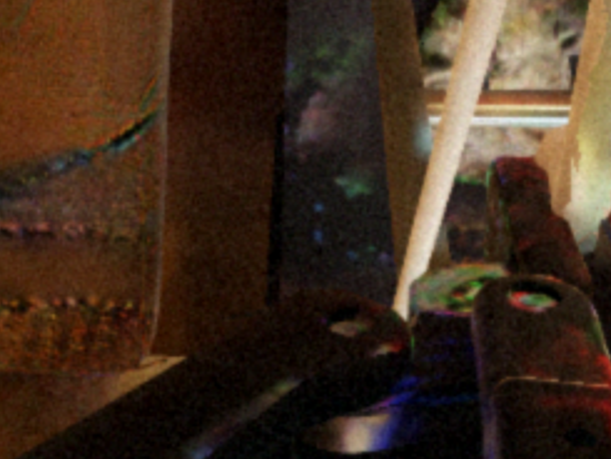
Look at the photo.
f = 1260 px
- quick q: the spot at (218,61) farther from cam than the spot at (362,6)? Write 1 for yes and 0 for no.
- 1
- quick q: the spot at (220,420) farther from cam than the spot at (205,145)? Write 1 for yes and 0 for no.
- 0
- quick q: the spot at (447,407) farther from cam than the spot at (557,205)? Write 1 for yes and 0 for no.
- 0
